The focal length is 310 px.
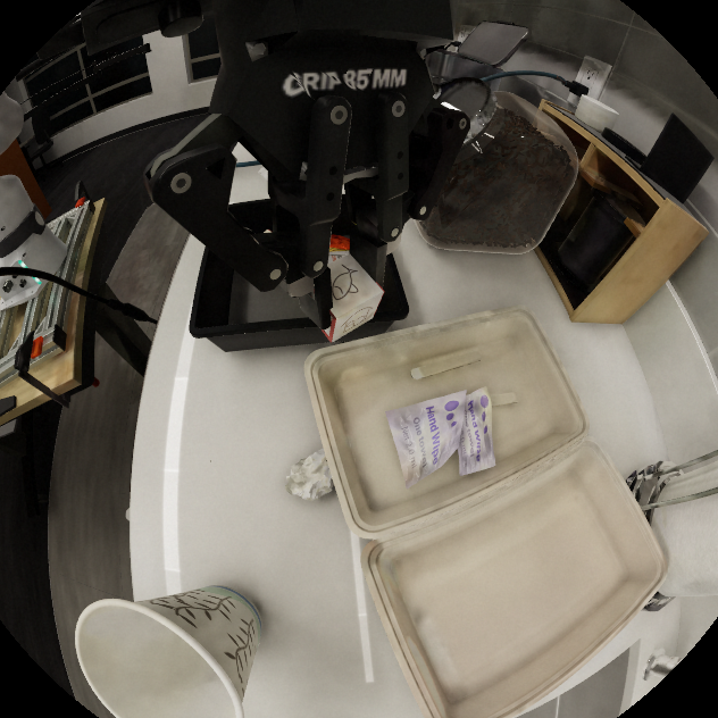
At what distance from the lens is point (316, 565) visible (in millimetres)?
185

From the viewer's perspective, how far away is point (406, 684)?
0.14 meters

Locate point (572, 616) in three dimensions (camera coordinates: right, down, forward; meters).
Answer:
(0.170, 0.206, 0.139)

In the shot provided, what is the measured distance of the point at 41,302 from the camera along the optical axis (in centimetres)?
37.7

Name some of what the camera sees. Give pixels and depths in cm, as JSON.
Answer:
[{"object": "dark blue cable", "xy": [575, 90], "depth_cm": 27.5}, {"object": "paper cup", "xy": [169, 642], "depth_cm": 11.0}, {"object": "block", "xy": [347, 276], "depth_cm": 14.9}, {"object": "beige takeout container", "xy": [573, 542], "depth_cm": 18.3}]

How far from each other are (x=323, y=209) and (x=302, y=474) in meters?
0.17

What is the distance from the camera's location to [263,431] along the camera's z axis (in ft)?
0.75

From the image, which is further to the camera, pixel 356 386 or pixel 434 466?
pixel 356 386

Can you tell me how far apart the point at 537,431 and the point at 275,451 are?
0.763ft

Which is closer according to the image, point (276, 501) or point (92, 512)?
point (276, 501)

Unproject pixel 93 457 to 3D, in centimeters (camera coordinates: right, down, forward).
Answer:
(-112.6, 41.9, 90.5)

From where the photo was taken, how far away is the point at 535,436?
9.58 inches

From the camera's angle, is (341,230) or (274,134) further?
(341,230)

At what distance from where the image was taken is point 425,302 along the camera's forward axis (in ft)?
1.00

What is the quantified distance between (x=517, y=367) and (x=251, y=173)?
0.47 m

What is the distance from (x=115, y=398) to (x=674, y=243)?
167.8 centimetres

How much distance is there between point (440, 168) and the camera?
0.384ft

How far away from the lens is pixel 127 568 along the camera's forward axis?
72.6 cm
